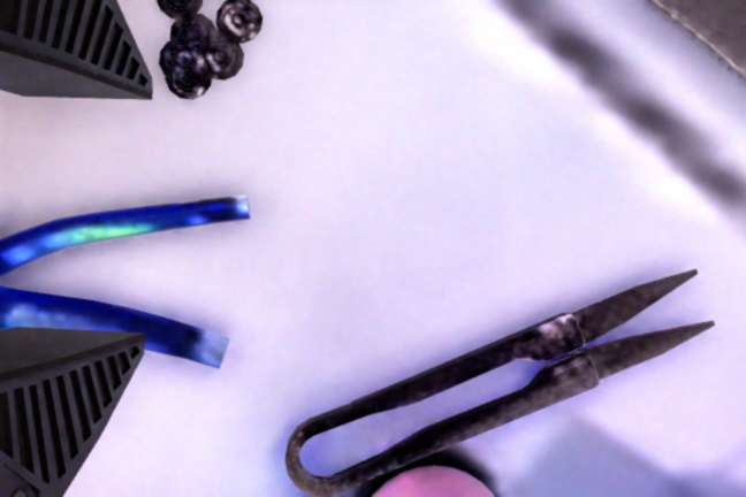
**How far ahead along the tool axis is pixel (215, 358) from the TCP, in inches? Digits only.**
0.9

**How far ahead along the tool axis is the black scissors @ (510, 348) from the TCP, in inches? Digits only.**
1.5

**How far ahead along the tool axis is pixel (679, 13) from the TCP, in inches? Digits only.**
2.1

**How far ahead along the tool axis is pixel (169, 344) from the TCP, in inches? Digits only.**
0.9

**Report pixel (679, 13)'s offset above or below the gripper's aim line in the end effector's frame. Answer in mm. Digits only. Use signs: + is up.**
49

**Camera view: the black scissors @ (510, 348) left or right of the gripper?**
right

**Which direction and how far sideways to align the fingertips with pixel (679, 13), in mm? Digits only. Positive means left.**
-125

